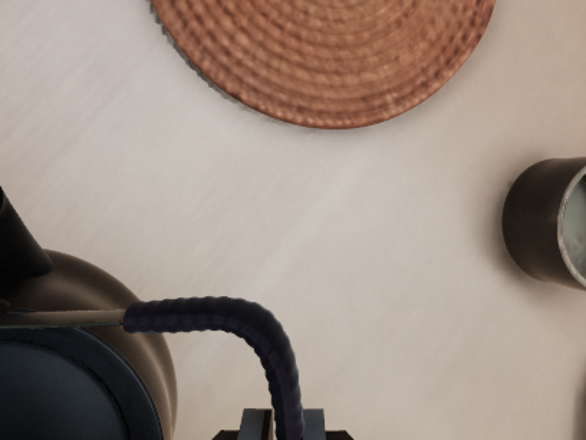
Which of the point at (463, 397) and the point at (190, 79) is at the greater distance from the camera?
=> the point at (463, 397)
I need to know: is the point at (362, 5) over 30 in from the camera?
=> no
How far off is the point at (252, 380) from whoever took this picture? I need it in inches.
=> 12.0 in
